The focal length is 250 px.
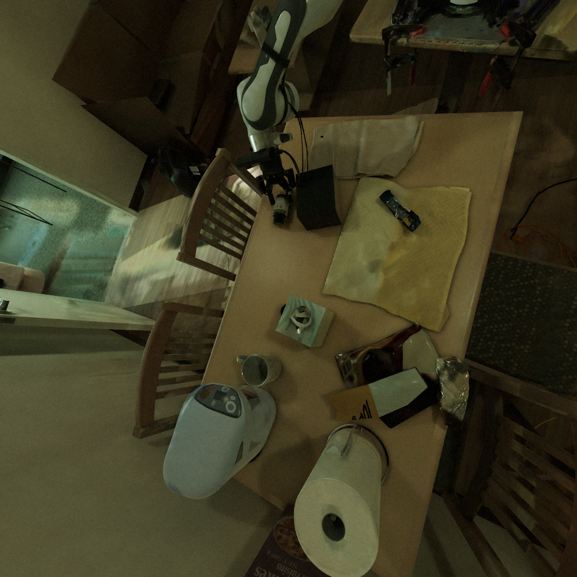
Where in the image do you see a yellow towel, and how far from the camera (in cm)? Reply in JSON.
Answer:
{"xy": [384, 247], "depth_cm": 75.4}

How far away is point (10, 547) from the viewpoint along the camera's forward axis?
48.7cm

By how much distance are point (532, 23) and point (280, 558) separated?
147.7cm

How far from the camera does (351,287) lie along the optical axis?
774 mm

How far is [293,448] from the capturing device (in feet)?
2.47

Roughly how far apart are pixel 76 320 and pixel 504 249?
7.695 feet

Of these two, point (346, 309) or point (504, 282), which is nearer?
point (346, 309)

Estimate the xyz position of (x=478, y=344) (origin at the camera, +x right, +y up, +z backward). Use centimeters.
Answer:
(68.9, -20.2, -90.7)

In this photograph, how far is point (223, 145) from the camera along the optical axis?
2.18 meters

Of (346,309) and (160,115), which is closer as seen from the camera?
(346,309)

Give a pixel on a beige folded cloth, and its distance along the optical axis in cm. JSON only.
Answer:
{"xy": [379, 138], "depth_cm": 82.9}

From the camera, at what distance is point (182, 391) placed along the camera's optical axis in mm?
1017

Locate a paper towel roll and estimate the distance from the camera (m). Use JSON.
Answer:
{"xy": [326, 490], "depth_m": 0.446}

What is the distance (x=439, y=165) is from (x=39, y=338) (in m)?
2.19

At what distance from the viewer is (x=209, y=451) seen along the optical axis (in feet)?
1.91

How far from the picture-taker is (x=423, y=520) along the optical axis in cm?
61.6

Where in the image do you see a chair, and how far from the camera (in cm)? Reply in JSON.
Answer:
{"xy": [192, 238], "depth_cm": 96.2}

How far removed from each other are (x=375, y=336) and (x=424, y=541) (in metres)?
0.74

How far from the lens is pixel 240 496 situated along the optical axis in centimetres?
78.5

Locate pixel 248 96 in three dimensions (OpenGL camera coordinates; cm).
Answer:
(-9.6, 46.4, -60.2)

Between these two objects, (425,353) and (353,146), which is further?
(353,146)

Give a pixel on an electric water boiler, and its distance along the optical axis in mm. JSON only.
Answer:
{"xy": [242, 424], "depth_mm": 592}

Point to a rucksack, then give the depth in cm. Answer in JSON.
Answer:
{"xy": [181, 171], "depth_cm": 194.1}
